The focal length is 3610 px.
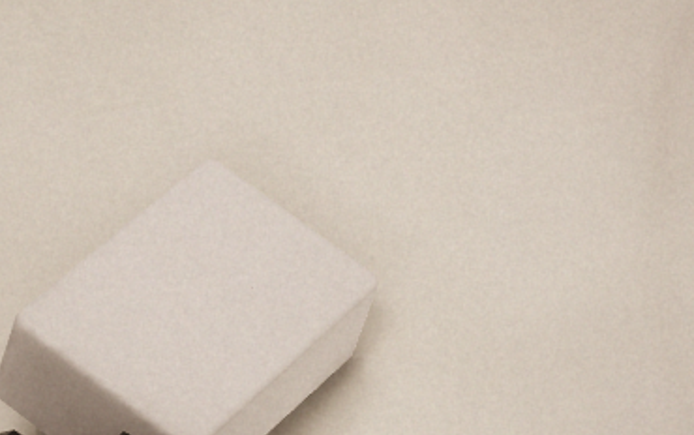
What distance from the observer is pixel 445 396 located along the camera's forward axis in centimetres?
172.3

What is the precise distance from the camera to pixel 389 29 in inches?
71.43

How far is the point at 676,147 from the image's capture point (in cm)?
179.1

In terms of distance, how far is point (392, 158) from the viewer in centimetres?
178.1

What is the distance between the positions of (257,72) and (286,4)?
0.137 feet

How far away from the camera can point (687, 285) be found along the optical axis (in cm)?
175.6

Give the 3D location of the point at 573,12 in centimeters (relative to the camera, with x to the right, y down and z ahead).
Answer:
(11.4, -10.4, 182.4)

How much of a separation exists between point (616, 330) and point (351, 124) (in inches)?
6.63

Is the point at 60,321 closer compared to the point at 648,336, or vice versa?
the point at 60,321

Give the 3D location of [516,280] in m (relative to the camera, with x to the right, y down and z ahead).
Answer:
(0.082, 0.030, 1.753)

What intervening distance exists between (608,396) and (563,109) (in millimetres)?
157

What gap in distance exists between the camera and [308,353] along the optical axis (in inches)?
65.25

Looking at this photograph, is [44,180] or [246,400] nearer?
[246,400]

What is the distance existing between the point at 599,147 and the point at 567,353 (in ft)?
0.376

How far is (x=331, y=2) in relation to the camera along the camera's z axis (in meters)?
1.820

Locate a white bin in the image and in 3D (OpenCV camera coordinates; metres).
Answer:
(186, 302), at (-0.073, 0.039, 1.649)

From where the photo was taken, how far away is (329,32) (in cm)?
181.2
